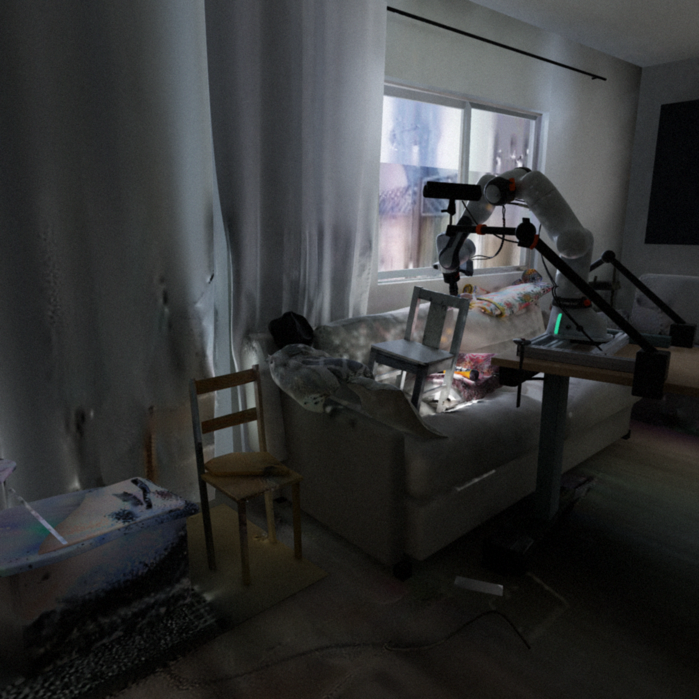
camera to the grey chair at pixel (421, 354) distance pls 2.24m
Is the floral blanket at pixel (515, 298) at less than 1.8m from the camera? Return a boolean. false
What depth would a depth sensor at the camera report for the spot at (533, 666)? 1.59m
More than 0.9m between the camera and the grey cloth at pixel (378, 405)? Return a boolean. true
